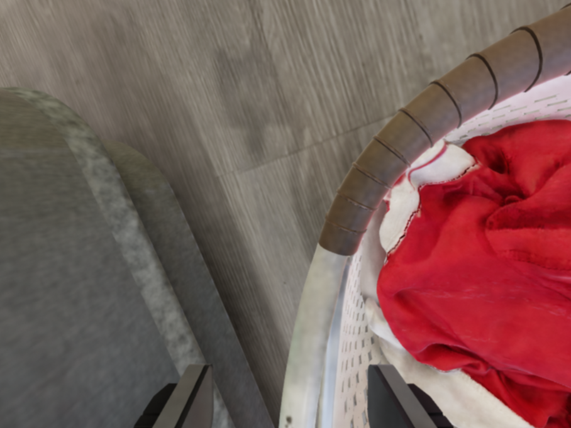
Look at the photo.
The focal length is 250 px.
* **range to the spot at pixel (7, 356):** 82 millimeters.
* **closer to camera (the spot at pixel (68, 282) vs the spot at pixel (189, 62)):** The spot at pixel (68, 282).
* **the spot at pixel (218, 361) to the spot at pixel (39, 52) dist:** 366 millimeters.
* **front-most of the spot at pixel (366, 220), the spot at pixel (218, 361):** The spot at pixel (366, 220).
* **the spot at pixel (175, 246) distance to camera:** 185 millimeters.
* **the spot at pixel (39, 52) depth value:** 266 millimeters.
* **true distance the spot at pixel (189, 62) to the spot at pixel (7, 356):** 232 millimeters.
